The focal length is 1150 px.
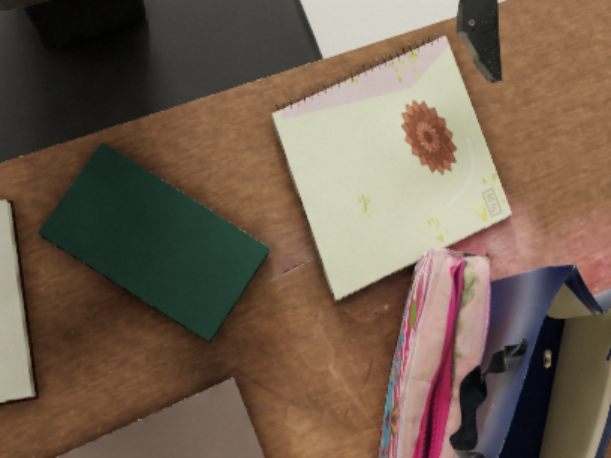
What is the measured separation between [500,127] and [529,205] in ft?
0.285

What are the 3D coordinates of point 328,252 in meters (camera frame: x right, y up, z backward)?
(0.023, -0.023, -1.135)

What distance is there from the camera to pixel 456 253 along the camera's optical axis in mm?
1074

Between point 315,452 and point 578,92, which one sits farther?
point 578,92

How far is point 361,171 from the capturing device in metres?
1.150

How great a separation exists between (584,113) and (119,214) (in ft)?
1.611

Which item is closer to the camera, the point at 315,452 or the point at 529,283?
the point at 529,283

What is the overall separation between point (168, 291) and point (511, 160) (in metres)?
0.374

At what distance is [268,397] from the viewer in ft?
3.694

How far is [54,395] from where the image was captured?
1.115 meters

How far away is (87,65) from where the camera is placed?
63.42 inches

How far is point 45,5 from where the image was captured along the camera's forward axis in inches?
57.45

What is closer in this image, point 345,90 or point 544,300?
point 544,300

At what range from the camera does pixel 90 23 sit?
5.145 feet

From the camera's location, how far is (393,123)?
116.0 cm

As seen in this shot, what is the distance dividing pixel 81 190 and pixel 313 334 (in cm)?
26.5

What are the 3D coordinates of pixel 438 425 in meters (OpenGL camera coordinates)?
(0.119, -0.176, -1.024)
